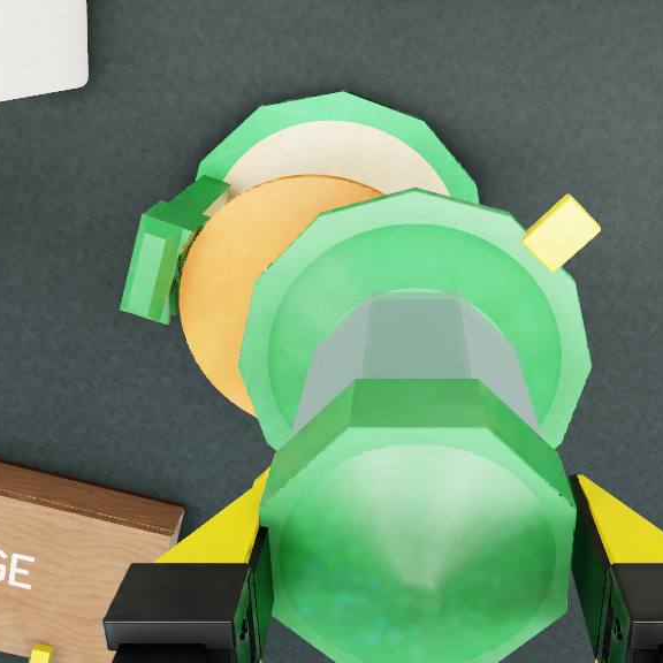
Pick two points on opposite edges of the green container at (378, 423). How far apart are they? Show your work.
Real span ≈ 9.8 cm
Opposite edges: (256, 415), (563, 436)
Apparent span = sqrt((563 - 256)^2 + (436 - 415)^2) = 308 px
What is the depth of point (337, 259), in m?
0.225
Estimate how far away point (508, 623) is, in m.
0.160
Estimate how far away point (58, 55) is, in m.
0.336
